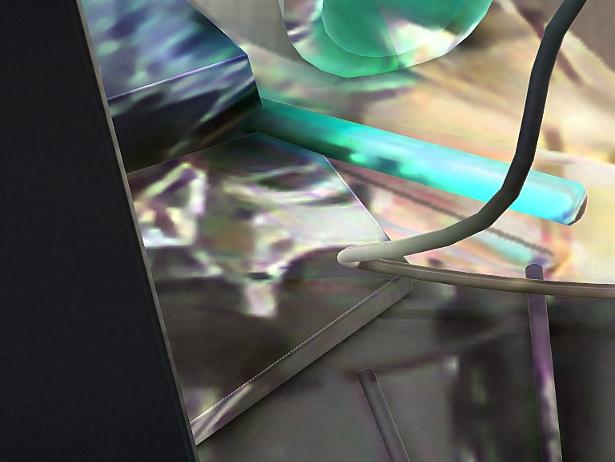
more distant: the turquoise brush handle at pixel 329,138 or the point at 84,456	The turquoise brush handle at pixel 329,138.
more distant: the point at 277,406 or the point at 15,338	The point at 277,406.
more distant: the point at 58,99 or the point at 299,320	The point at 299,320.
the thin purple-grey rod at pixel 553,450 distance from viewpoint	0.428 m.
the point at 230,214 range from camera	0.484 m.
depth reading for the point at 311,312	0.456 m.
